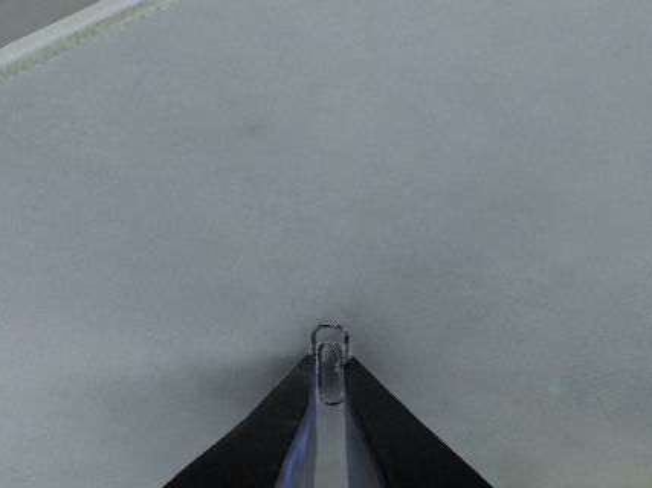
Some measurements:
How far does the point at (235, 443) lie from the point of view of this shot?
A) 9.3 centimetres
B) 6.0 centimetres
A) 9.3 centimetres

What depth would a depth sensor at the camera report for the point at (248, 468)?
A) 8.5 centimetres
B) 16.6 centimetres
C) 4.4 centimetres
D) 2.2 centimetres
A) 8.5 centimetres

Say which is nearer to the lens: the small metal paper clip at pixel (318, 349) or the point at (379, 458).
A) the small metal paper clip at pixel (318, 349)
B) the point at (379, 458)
B) the point at (379, 458)

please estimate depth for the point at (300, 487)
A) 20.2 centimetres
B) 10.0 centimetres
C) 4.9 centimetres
B) 10.0 centimetres

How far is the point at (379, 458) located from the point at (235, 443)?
2.2 centimetres

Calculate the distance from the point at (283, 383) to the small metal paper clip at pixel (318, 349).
1.5 centimetres

